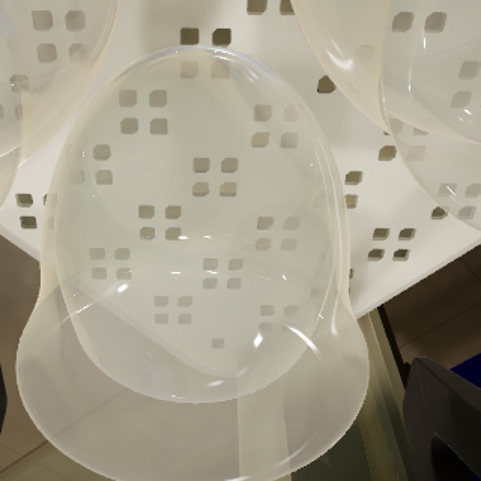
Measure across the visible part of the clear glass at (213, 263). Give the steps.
Actual span ~ 5.7 cm
Edge pixels: (40, 263), (350, 263)
Span in the image = 350 - 40 = 310 px
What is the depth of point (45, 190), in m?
0.175
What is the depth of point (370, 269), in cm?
19.3
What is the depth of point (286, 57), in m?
0.152
